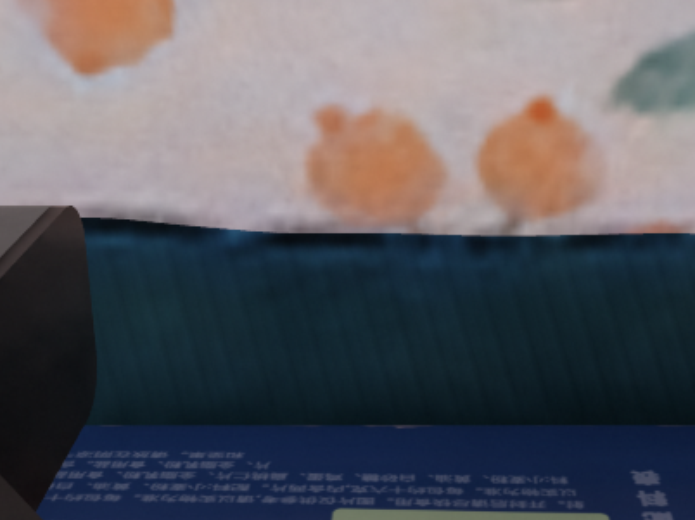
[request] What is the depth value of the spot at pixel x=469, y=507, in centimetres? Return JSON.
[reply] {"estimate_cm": 18.7}
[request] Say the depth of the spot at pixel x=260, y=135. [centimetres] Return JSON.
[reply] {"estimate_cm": 19.7}
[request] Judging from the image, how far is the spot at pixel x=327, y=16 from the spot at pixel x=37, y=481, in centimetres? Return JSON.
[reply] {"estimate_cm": 10.8}
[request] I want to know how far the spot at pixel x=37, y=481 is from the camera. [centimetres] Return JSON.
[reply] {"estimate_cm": 10.1}
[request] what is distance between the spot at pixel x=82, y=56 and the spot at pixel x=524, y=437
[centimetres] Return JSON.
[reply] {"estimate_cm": 10.1}
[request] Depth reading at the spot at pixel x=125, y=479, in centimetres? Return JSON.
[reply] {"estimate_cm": 19.7}
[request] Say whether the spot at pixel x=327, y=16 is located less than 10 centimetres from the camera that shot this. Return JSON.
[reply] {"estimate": false}
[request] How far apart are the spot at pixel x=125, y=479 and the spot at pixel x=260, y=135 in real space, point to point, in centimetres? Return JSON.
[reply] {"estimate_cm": 6.2}
